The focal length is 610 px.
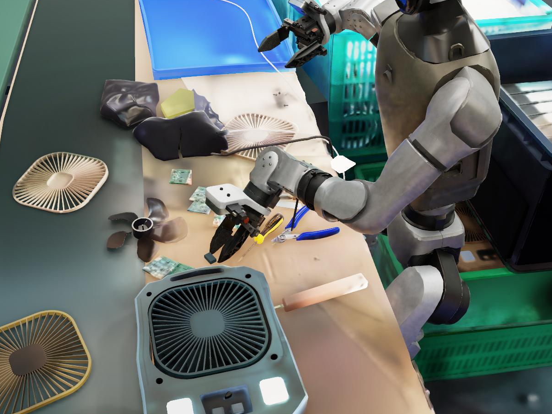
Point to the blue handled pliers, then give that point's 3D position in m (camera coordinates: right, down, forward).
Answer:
(309,236), at (0.056, 0.050, 1.044)

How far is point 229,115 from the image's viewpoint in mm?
1339

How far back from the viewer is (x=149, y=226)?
105.6 cm

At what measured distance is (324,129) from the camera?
1.520m

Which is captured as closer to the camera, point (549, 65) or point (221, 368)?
point (221, 368)

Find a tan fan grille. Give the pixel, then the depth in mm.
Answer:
(46,183), 1138 mm

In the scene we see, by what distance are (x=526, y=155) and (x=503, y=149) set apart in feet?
0.313

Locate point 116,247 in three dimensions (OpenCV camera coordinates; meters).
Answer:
(-0.262, 0.066, 1.005)

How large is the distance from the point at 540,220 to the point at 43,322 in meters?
1.026

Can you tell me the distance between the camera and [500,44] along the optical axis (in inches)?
62.11

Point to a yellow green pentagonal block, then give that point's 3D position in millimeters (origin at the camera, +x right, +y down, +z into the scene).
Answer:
(173, 102), at (-226, -230, 1348)

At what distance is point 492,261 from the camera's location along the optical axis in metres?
1.657

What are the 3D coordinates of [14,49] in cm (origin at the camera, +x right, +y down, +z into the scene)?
(-67.6, -40.6, 156.9)

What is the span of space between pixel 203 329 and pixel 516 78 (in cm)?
122.1

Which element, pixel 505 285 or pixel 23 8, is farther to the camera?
pixel 23 8

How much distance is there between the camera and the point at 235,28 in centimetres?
165.9

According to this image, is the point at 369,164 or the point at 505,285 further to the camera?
the point at 369,164

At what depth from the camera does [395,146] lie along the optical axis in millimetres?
962

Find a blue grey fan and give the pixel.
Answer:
(239, 359)

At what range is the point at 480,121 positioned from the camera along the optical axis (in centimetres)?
76.4

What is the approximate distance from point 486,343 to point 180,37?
3.782 ft

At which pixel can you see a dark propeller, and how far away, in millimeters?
(156, 211), 1081 millimeters
